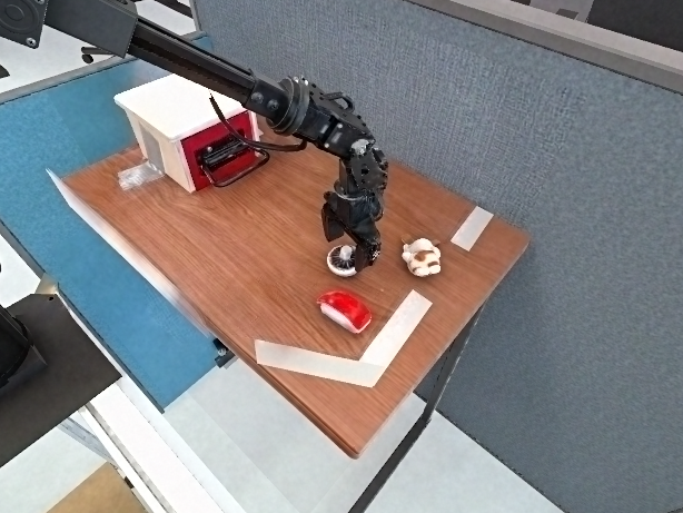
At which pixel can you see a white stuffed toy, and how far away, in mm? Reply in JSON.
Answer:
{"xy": [418, 262], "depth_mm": 517}

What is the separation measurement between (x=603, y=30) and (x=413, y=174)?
31.6 centimetres

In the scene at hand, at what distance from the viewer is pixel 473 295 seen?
519 millimetres

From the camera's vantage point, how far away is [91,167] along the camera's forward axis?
2.218 feet

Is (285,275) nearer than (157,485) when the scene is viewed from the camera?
No

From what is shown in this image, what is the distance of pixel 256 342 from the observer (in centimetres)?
47.5

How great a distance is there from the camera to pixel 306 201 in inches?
24.79

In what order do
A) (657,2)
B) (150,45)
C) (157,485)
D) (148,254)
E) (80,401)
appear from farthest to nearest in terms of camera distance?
(657,2) > (148,254) > (80,401) > (157,485) > (150,45)

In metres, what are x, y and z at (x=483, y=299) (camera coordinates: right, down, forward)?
(0.183, 0.055, 0.520)

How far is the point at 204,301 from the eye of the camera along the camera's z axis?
1.679 feet

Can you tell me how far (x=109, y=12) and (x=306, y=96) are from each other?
0.137m

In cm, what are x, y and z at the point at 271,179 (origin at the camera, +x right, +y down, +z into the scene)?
(-10.8, -12.2, 66.3)

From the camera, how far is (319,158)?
27.59 inches

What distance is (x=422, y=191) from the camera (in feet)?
2.127

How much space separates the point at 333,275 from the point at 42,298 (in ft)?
1.068

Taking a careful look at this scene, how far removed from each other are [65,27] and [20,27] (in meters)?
0.040

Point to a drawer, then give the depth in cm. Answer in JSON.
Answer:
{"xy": [206, 158], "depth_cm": 61.3}

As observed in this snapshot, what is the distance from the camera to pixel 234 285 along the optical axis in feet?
1.730

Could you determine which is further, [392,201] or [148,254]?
[392,201]
